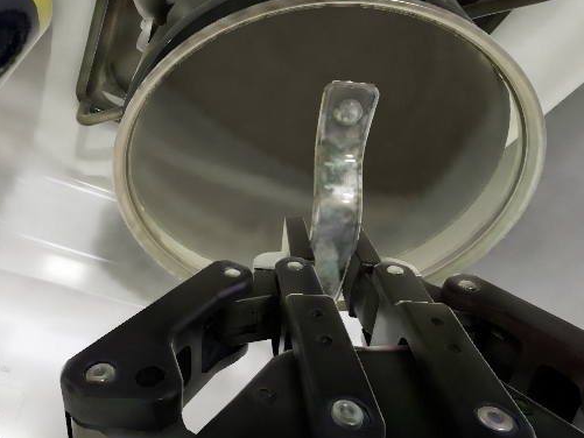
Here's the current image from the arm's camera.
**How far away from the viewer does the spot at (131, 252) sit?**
32 centimetres

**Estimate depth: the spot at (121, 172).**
17 centimetres

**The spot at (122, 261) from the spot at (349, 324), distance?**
20 centimetres

